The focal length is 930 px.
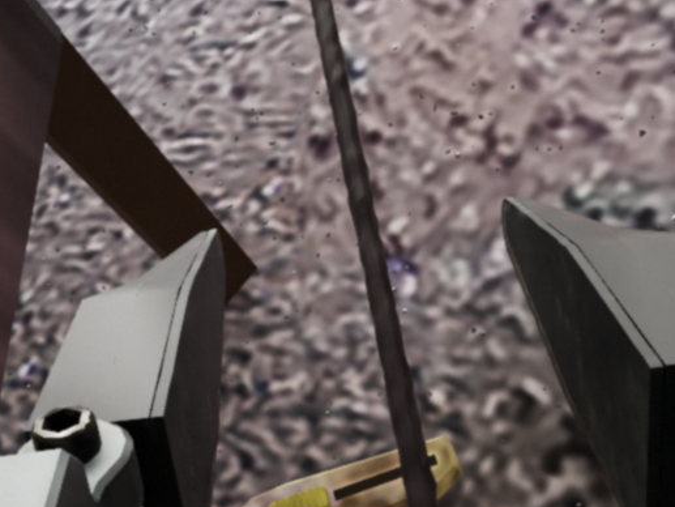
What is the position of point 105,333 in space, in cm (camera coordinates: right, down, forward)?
(-2.4, 0.8, 9.5)

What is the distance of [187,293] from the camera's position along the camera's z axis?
0.10 m

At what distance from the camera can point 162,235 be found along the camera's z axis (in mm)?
402

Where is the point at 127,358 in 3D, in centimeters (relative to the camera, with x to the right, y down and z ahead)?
(-2.1, 1.0, 9.0)

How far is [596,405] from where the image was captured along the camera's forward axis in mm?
99

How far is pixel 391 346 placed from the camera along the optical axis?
0.508 ft

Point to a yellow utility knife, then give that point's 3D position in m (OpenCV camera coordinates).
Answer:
(317, 502), at (-0.008, 0.102, 0.380)

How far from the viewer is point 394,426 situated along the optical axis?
0.15 metres

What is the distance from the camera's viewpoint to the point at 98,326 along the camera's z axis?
0.318ft

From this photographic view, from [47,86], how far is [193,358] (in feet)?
0.59

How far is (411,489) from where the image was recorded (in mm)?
143

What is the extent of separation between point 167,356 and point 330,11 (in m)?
0.12

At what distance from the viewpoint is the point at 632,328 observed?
8.6 cm
